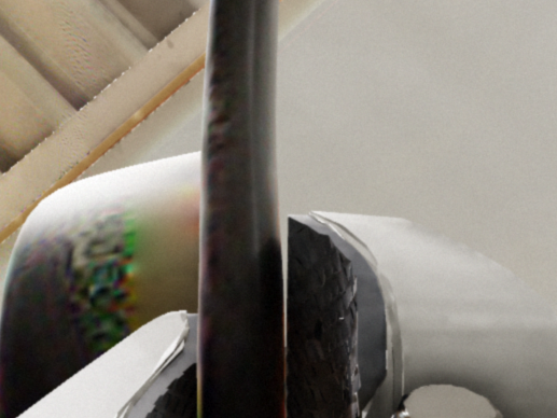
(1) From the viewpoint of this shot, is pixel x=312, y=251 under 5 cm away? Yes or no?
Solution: no
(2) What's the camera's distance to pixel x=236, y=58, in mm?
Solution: About 107 mm.
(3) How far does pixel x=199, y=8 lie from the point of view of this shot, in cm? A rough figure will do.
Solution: Looks like 51 cm.
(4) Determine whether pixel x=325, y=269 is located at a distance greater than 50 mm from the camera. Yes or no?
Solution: yes
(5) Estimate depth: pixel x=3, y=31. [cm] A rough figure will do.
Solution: Close to 48 cm.
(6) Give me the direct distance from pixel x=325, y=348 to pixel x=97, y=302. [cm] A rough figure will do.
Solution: ~6 cm
